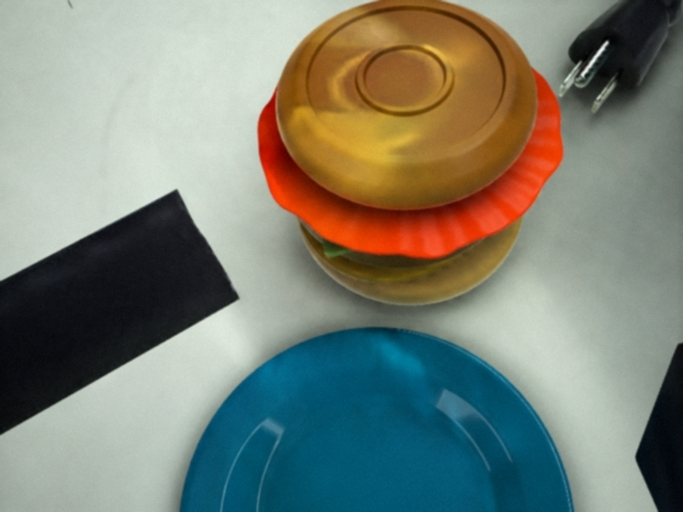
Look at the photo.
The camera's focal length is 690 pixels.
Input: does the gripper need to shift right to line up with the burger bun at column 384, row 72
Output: Yes
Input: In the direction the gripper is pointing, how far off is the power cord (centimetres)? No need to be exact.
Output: Approx. 15cm
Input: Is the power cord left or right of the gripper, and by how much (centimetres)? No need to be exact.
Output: Right: 9cm
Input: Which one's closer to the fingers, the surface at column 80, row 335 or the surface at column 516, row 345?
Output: The surface at column 516, row 345
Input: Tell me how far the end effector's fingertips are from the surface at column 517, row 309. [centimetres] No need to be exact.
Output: Approx. 12cm
